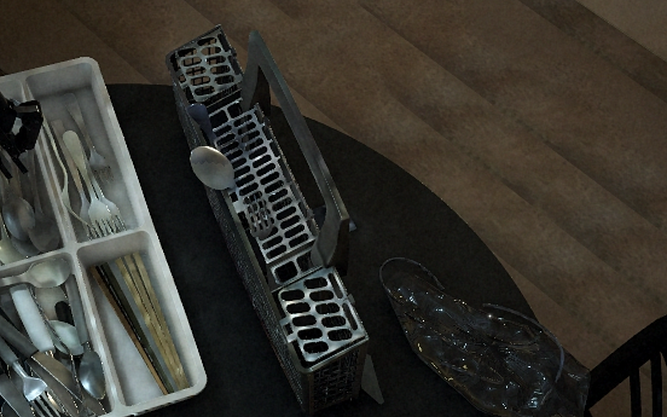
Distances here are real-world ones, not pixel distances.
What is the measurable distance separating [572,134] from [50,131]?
4.413 feet

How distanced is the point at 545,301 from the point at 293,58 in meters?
0.805

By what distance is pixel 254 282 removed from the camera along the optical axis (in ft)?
3.715

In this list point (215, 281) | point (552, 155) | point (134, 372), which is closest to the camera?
point (134, 372)

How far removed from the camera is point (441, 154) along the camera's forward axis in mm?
2252

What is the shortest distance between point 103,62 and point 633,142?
1215 mm

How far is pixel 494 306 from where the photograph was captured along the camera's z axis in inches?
47.11

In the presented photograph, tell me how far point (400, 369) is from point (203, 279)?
258 millimetres

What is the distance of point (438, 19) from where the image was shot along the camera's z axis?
246.7 centimetres

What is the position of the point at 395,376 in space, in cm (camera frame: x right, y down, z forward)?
(7.2, 19.3, 117.6)

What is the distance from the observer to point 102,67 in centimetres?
231.7

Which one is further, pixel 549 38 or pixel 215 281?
pixel 549 38

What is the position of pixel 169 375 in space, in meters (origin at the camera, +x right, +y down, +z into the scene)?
(-0.186, 0.189, 1.153)

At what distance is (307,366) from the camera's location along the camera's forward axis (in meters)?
1.157

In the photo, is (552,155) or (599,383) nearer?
(599,383)

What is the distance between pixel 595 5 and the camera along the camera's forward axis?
2.529 metres

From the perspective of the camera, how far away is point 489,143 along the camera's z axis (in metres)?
2.278
